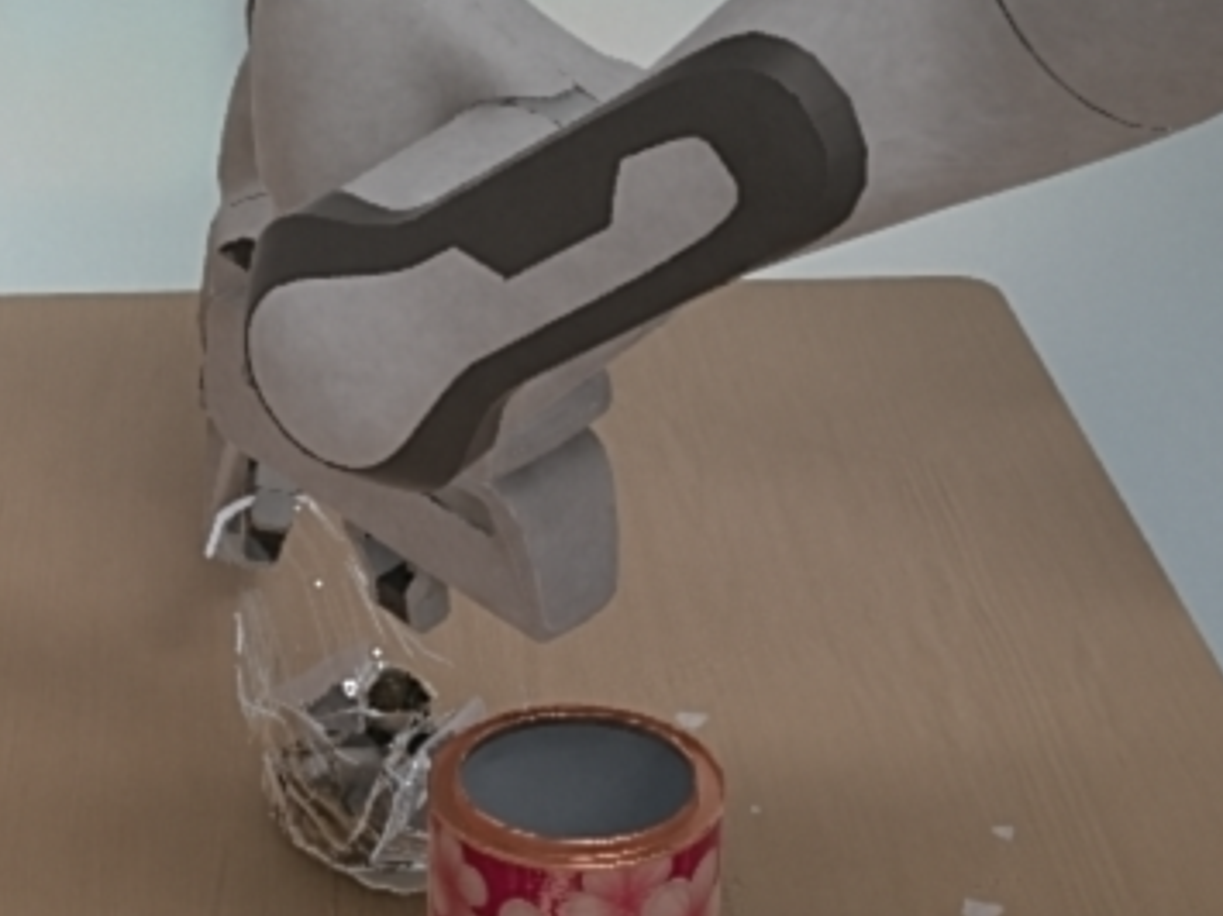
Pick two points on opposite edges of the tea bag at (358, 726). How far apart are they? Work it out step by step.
Real size: about 3.8 cm
Edges: (323, 716), (406, 740)
Size in the image = sqrt((406 - 323)^2 + (740 - 716)^2) = 86 px
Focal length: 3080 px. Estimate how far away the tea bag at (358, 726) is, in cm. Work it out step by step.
Distance = focal length * real size / size in the image = 3080 * 3.8 / 86 = 136.1 cm
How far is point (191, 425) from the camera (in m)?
1.686
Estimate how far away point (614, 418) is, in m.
1.693
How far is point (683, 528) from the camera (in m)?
1.579
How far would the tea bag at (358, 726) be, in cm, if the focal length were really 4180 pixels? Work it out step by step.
Distance = focal length * real size / size in the image = 4180 * 3.8 / 86 = 184.7 cm
